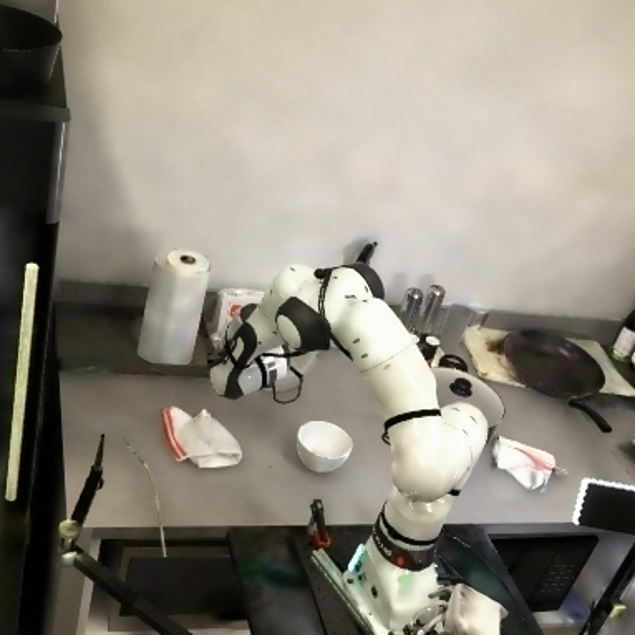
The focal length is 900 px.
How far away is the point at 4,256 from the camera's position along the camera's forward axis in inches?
58.43

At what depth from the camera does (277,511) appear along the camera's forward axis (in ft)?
6.506

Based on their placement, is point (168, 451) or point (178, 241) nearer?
point (168, 451)

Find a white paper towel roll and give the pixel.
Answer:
[159, 334]

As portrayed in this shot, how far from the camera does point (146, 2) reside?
2037 millimetres

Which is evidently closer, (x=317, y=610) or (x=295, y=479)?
(x=317, y=610)

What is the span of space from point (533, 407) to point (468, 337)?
312 mm

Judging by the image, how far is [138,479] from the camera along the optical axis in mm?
1954

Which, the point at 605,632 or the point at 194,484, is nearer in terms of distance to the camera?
the point at 194,484

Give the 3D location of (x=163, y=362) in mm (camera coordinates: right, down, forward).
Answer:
(-396, 115, 2297)

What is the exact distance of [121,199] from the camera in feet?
7.521

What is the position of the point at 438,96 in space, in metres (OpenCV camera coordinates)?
(0.312, -0.572, 2.372)

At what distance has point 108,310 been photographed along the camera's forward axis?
2.439m

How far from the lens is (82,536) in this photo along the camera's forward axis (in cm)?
181.4

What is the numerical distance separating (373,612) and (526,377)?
3.718 ft

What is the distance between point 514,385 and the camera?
2664mm

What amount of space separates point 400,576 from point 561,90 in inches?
56.43

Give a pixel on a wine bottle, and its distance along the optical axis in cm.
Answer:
(624, 340), 292.7 cm

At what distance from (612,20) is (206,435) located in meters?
1.484
